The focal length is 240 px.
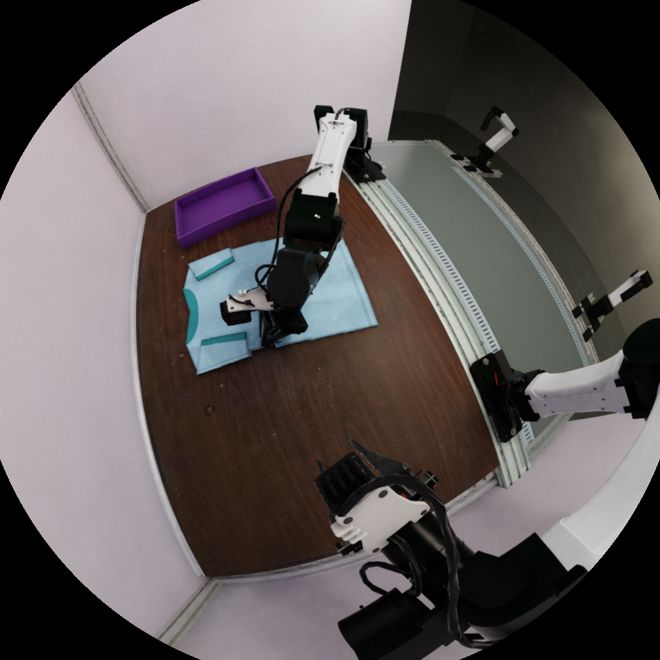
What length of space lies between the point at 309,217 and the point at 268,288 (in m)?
0.119

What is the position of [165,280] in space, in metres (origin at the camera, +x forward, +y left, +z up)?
(0.538, 0.435, 0.131)

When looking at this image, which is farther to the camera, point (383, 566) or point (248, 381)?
point (248, 381)

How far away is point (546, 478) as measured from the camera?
11.80 inches

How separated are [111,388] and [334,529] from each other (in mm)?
542

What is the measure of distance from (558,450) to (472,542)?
32.5 cm

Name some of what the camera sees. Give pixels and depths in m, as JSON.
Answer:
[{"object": "box", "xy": [237, 192], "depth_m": 0.651}]

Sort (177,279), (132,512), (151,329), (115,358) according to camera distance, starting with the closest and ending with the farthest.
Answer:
(132,512), (115,358), (151,329), (177,279)

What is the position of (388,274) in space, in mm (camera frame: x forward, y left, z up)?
(549, -138, 129)

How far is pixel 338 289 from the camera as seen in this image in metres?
0.525

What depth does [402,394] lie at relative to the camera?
0.453 metres

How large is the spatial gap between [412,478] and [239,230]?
26.30 inches

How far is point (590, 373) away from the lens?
177 mm

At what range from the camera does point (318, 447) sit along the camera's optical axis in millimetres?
415

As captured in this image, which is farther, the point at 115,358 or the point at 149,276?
the point at 149,276

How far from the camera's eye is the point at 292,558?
0.327 metres

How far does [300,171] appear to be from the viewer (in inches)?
27.44

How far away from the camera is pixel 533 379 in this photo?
0.301 metres
